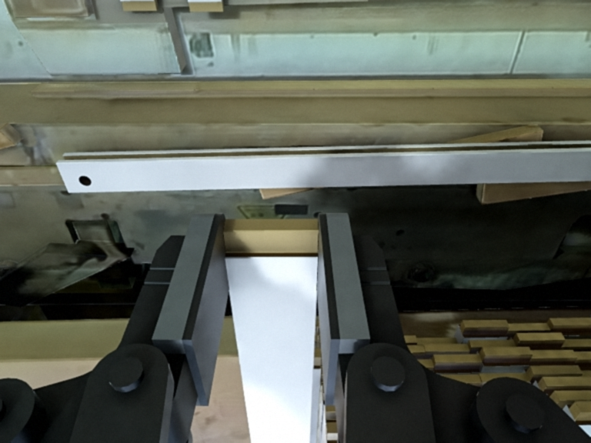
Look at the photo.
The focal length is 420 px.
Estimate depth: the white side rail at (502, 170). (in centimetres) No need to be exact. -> Estimated at 27 cm.
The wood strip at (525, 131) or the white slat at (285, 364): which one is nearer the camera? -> The closer one is the white slat.
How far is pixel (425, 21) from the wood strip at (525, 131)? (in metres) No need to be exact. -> approx 0.12 m
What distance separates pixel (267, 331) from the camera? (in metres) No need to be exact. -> The camera is 0.12 m from pixel (267, 331).
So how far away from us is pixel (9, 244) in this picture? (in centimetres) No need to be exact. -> Its depth is about 39 cm.
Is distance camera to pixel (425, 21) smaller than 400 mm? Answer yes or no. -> yes
